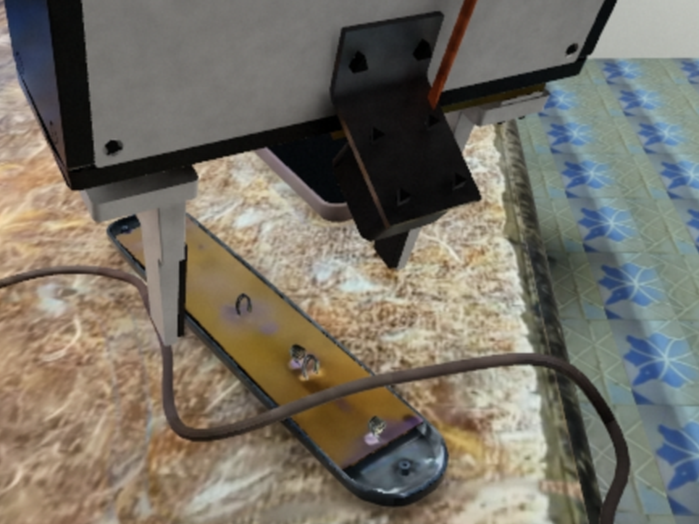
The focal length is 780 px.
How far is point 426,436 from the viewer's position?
0.983ft

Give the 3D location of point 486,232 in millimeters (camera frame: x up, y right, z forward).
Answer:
(16, 73, 424)

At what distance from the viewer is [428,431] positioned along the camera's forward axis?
11.80 inches

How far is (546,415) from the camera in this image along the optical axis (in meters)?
0.313

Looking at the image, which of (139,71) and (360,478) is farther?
(360,478)

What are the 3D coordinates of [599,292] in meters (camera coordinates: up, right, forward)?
(-0.078, 0.635, 2.024)

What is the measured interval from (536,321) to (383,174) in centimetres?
20.1

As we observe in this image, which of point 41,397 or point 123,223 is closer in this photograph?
point 41,397

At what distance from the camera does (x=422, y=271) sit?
39.5 cm

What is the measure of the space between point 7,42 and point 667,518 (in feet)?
4.517

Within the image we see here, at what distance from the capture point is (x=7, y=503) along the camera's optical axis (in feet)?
0.919

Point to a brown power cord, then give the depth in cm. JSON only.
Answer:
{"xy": [593, 392], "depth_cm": 27.9}

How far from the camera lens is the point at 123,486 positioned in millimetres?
286

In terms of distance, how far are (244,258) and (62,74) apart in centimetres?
26.4

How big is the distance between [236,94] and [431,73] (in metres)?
0.055

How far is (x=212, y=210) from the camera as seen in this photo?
1.470 ft

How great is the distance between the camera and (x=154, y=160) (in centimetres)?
17.3

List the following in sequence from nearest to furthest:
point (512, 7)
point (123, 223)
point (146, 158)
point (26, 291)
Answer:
point (146, 158)
point (512, 7)
point (26, 291)
point (123, 223)
